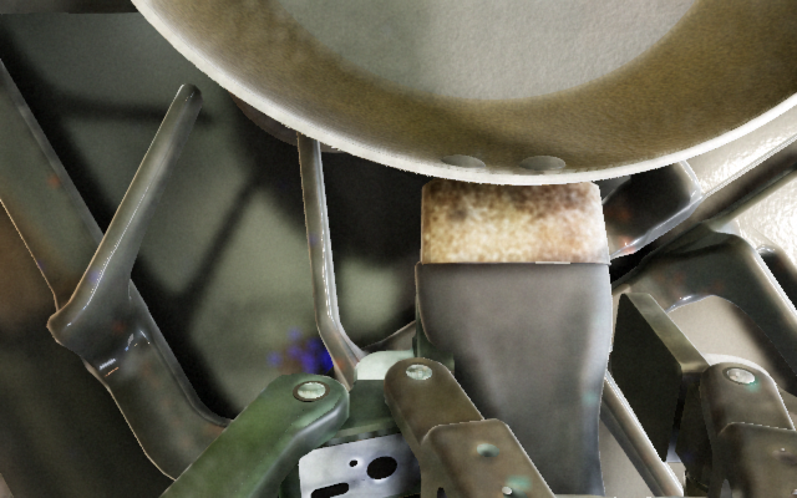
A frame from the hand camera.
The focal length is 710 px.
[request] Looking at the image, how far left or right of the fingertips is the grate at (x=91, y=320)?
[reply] Left 10.9 cm
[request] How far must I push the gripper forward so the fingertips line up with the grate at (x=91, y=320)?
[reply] 0.7 cm
